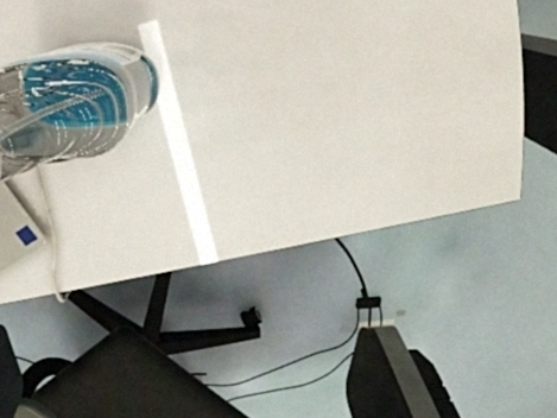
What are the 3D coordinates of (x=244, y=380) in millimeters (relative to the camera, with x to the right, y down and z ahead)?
(-118, 635, 1562)

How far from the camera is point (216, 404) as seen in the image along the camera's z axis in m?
0.950

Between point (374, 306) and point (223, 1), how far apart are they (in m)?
1.269

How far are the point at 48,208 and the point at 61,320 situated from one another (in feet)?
3.841

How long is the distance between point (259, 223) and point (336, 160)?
0.095 metres

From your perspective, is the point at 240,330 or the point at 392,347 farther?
the point at 240,330

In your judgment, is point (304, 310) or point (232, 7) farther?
point (304, 310)

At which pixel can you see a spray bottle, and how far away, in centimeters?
[125,82], 24.6 centimeters

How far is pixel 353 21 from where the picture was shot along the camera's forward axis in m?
0.359

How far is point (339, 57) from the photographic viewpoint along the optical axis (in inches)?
14.61

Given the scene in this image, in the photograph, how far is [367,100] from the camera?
0.389m

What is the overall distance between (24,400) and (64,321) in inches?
30.61

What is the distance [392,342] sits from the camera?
83mm

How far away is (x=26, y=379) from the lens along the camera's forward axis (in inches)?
32.54

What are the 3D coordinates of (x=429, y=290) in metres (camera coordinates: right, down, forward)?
(0.530, 0.270, 1.476)

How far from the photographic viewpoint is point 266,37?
357 mm

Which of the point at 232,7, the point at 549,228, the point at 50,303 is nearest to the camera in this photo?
the point at 232,7

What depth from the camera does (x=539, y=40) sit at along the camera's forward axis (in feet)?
2.114

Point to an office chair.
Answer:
[84, 405]
